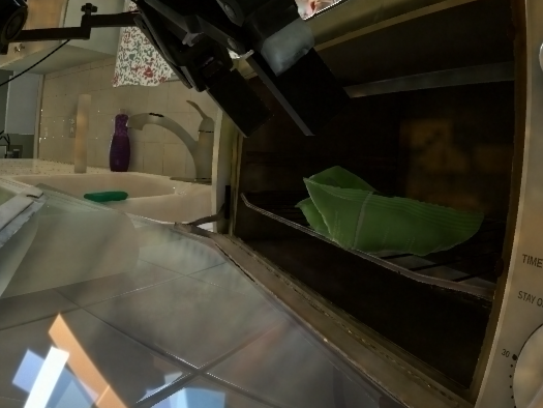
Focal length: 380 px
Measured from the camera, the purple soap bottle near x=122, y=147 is 137.0 cm away.
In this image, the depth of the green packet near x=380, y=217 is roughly 17.0 cm.
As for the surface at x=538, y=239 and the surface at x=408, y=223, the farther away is the surface at x=408, y=223.
